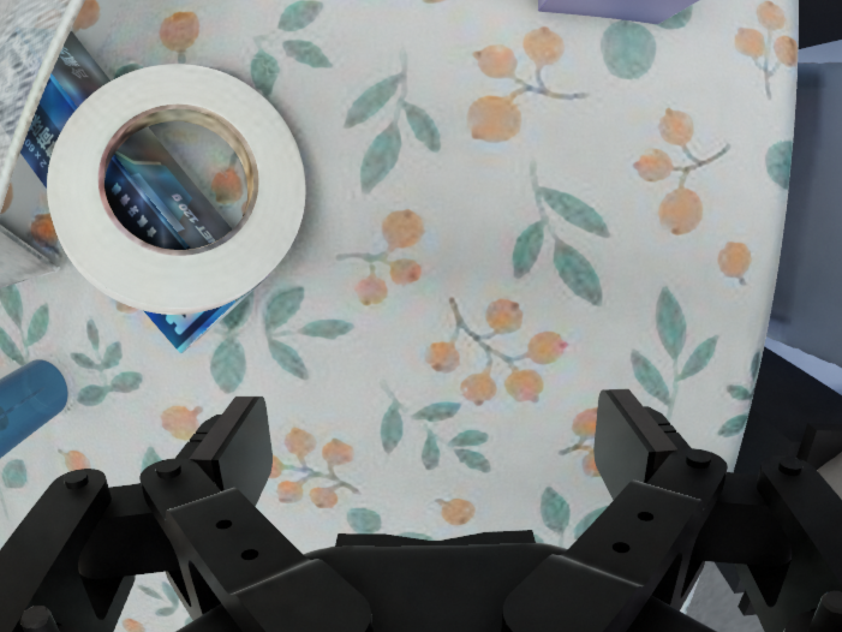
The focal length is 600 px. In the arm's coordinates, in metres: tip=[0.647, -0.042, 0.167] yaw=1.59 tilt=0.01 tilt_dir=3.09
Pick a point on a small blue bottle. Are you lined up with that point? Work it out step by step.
Small blue bottle: pixel (7, 422)
Going straight down, the gripper lands at: (429, 280)
Error right in the picture: about -0.250 m
Error up in the picture: about -0.061 m
Picture right, in the arm's axes = (cos(yaw), sin(yaw)) = (cos(1.59), sin(1.59)) = (-0.019, 1.000)
Picture up, in the arm's axes = (-sin(yaw), cos(yaw)) = (-1.000, -0.019)
Move = error right * picture right + error up * picture up = -0.250 * (-0.019, 1.000) + (-0.061) * (-1.000, -0.019) = (0.066, -0.249) m
New position = tip + move = (0.647, -0.042) + (0.066, -0.249) = (0.713, -0.291) m
Length of the move = sqrt(0.066^2 + (-0.249)^2) = 0.258 m
Lined up (within 0.02 m)? 0.258 >= 0.02, so no
